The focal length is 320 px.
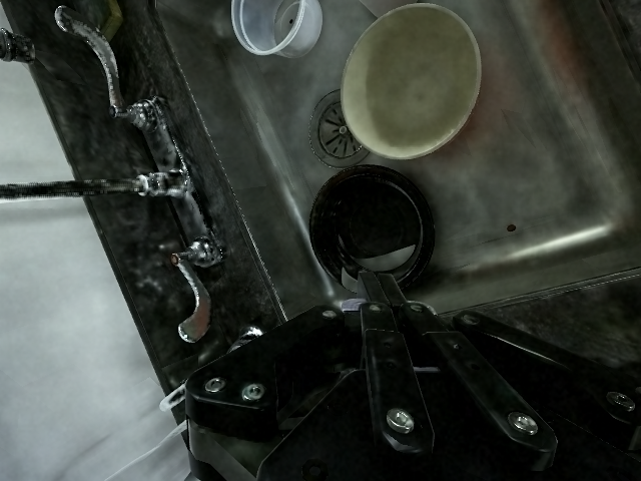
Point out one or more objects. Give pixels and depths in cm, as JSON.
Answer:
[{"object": "round black container", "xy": [373, 216], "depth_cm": 48.3}, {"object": "tap handle", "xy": [68, 23], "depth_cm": 35.4}, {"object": "tap spout", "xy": [30, 188], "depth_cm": 30.2}, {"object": "translucent plastic tub", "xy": [257, 41], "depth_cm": 47.5}, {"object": "cream bowl", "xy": [432, 98], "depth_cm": 39.3}]

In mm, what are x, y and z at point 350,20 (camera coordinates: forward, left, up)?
(449, -41, 305)

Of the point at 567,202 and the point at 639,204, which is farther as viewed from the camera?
the point at 567,202

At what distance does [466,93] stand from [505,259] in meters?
0.201

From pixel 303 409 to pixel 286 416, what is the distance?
376mm

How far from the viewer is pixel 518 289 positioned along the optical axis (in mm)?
312

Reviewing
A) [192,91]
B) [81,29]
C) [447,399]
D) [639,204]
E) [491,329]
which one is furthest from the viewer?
[192,91]

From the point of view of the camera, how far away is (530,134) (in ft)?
1.218

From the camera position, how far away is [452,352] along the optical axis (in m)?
0.090

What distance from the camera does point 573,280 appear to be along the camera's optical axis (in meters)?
0.276

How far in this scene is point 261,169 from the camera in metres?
0.513

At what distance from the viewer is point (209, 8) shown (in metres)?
0.508

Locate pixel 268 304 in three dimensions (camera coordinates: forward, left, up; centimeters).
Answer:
(42.8, 6.8, -8.4)

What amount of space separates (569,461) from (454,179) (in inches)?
15.63

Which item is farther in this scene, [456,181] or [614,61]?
[456,181]

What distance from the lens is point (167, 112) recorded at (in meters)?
0.441

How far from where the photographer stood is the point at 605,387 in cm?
8.5

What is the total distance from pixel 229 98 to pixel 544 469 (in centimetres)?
55.5
